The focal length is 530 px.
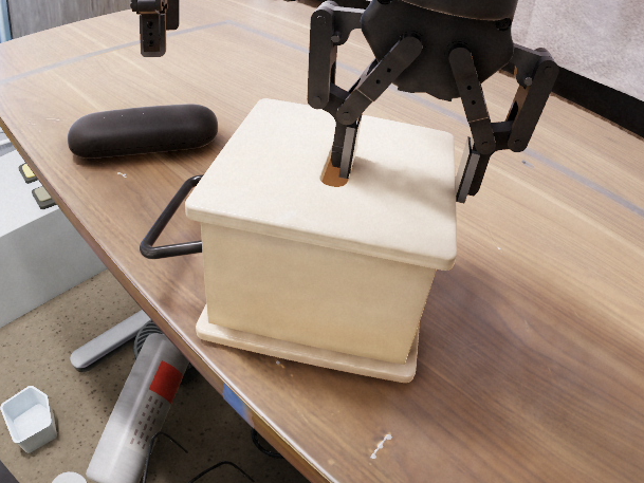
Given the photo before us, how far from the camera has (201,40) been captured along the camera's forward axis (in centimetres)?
81.8

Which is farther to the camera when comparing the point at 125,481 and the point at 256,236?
the point at 125,481

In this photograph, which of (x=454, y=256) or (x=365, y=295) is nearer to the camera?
(x=454, y=256)

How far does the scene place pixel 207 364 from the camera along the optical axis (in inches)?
13.27

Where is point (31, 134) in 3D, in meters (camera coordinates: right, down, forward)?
(-0.344, -0.126, 0.548)

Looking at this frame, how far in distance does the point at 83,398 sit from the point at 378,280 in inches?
47.66

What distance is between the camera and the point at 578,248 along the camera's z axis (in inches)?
18.43

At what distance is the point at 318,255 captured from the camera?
29.1 cm

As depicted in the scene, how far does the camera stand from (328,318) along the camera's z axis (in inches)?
12.65

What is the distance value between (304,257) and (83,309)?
1388 millimetres

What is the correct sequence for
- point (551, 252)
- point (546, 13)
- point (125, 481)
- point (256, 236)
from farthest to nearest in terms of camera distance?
point (125, 481) > point (546, 13) > point (551, 252) > point (256, 236)

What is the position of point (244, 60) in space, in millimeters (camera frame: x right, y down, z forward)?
(-118, -272, 755)

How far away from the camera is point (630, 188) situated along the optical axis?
1.891 feet

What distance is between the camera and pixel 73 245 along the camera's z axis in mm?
1458

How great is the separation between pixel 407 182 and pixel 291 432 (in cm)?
16.8

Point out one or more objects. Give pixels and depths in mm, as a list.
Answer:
- drawer (178, 248): 340 mm
- tub (31, 412): 1173 mm
- light wooden box (269, 271): 306 mm
- black glasses case (104, 125): 500 mm

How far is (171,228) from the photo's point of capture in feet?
1.440

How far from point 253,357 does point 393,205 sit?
139 mm
